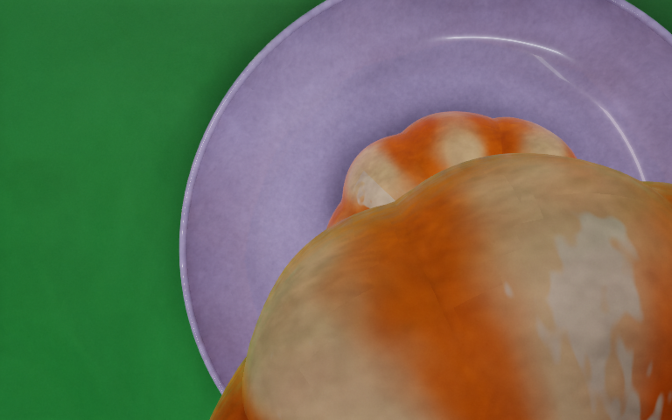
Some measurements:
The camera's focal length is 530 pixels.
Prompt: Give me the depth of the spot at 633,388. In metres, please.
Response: Looks like 0.059 m.

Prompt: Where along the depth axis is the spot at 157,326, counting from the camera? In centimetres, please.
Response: About 23.0 cm.

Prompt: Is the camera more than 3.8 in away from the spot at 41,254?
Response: Yes.

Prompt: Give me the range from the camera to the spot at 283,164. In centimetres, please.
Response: 20.8 cm, roughly.

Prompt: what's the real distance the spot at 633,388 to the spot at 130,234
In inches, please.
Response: approx 8.1 in

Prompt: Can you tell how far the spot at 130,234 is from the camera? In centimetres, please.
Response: Its depth is about 22.5 cm.

